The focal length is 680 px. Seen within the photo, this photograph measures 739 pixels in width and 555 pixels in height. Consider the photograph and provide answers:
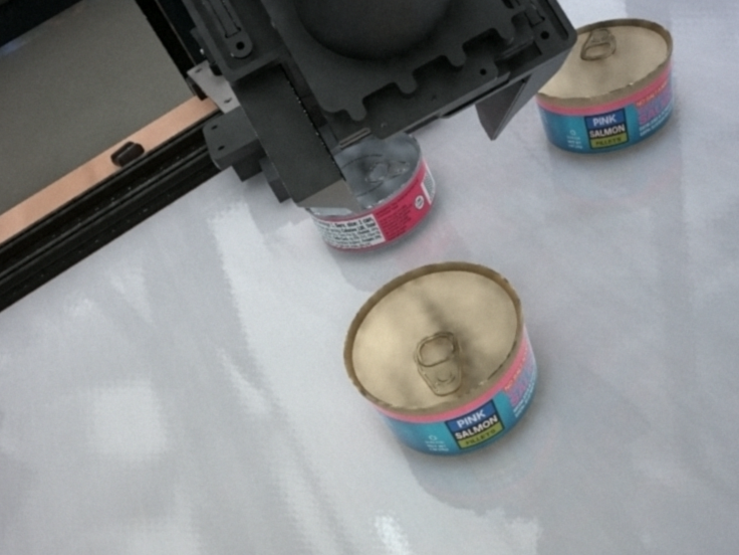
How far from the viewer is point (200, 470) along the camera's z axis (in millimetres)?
364

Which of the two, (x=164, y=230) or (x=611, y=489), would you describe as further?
(x=164, y=230)

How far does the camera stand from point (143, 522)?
0.354 meters

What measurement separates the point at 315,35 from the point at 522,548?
0.210m

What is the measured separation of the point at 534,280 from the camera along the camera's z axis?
36.8 cm

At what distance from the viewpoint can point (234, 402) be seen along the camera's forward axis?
0.389 m

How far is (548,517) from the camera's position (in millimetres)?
277

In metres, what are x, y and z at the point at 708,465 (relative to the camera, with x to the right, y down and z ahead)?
(0.133, 0.073, 0.268)

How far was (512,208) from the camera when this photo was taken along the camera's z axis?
0.415 metres

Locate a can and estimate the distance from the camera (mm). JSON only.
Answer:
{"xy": [412, 199], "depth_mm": 421}

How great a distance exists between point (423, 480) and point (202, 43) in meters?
0.525

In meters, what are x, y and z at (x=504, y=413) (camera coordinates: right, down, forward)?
(0.059, 0.059, 0.298)

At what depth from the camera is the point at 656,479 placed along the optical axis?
10.69 inches

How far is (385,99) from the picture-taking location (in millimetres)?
244

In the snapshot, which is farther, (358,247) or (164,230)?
(164,230)

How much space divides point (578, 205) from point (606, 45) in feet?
0.353

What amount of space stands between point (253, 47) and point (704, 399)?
23.3cm

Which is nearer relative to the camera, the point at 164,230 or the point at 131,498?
the point at 131,498
